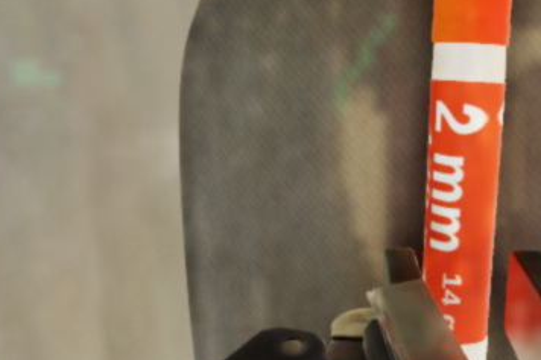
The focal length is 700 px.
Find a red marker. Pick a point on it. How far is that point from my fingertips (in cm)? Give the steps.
Where the fingertips would meet: at (460, 286), depth ≈ 17.0 cm
Red marker: at (458, 149), depth ≈ 16.7 cm
Forward = object depth - fingertip depth = 16.7 - 17.0 = -0.3 cm
Right of the fingertips ≈ -0.1 cm
Down from the fingertips ≈ -3.3 cm
Total distance = √(forward² + right² + down²) = √((-0.3)² + (-0.1)² + (-3.3)²) = 3.3 cm
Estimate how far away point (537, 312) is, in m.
0.145
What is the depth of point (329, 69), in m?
0.176
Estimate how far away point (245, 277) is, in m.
0.201
